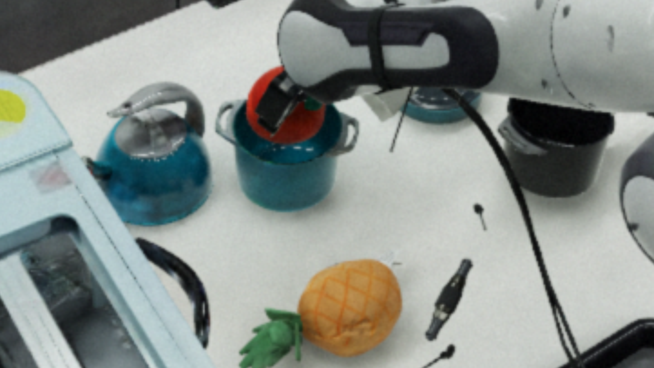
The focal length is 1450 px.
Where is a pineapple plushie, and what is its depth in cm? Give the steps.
Location: (365, 300)
Endpoints: (256, 333), (402, 294)
Apparent span = √((402 - 256)² + (333 - 294)²) = 151 px
Actual span ≈ 14.1 cm
Distance from the camera = focal length × actual span / apparent span = 1450 × 14.1 / 151 = 135.4 cm
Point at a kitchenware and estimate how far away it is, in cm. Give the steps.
Location: (156, 131)
Endpoints: (114, 134), (186, 134)
Apparent span = 186 - 114 = 72 px
Actual span ≈ 7.2 cm
Distance from the camera = focal length × actual span / apparent span = 1450 × 7.2 / 72 = 145.0 cm
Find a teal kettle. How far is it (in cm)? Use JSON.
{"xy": [125, 182], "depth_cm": 147.1}
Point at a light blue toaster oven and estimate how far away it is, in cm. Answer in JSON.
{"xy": [26, 281], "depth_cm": 120.4}
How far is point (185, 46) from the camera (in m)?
1.707
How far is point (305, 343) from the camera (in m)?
1.405
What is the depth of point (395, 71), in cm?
110.7
